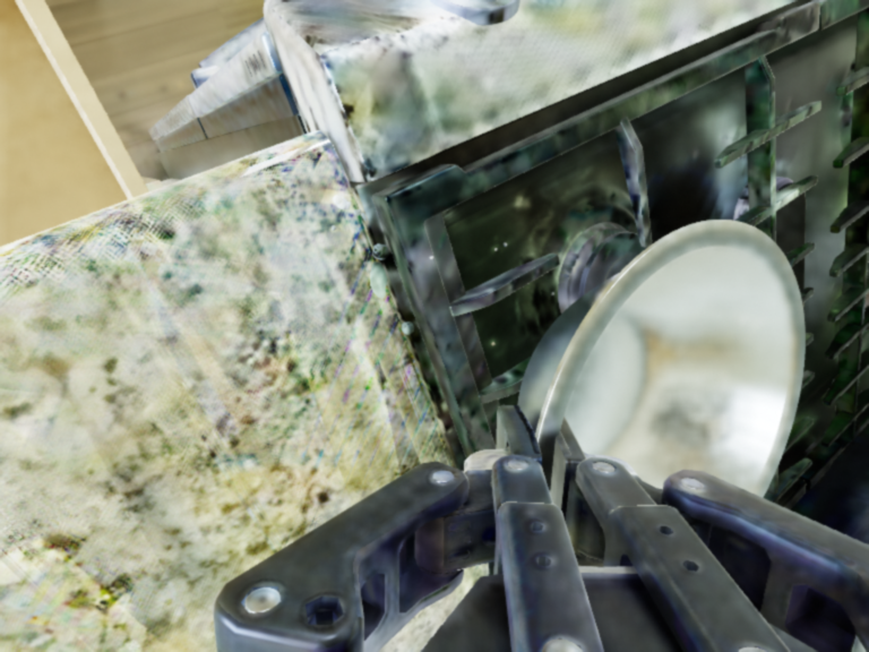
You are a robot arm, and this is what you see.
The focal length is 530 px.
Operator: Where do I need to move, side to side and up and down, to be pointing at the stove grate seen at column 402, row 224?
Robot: left 5cm and up 6cm
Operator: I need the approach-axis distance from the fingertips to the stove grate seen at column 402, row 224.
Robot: 10cm
